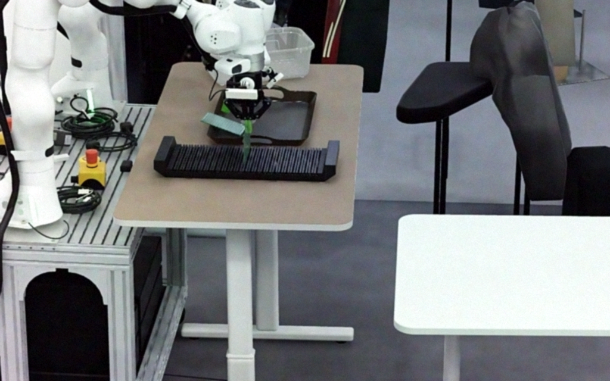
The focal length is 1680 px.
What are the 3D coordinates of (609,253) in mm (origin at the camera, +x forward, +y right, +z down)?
(4011, 727, 151)

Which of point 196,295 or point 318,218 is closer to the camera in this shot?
point 318,218

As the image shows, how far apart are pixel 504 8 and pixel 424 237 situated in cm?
187.1

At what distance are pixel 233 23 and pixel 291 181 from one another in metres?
0.442

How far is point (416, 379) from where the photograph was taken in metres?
5.235

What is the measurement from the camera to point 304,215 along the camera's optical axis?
4.212 m

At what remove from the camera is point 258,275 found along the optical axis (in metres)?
5.364

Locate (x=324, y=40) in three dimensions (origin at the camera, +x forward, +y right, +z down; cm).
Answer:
(632.3, 7.3, -56.6)

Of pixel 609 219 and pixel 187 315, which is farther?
pixel 187 315

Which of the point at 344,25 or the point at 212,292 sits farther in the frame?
the point at 344,25

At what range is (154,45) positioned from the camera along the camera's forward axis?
6.622 metres

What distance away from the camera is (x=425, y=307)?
3.759 m

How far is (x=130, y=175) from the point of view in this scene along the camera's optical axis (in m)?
4.451

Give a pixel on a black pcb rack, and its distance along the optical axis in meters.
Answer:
(196, 158), 4.492 meters

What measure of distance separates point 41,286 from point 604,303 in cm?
155.8

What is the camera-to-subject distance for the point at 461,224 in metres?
4.170

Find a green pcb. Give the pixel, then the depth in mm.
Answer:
(214,118), 4750 mm

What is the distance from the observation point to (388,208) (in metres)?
6.436

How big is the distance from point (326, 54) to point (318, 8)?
0.176m
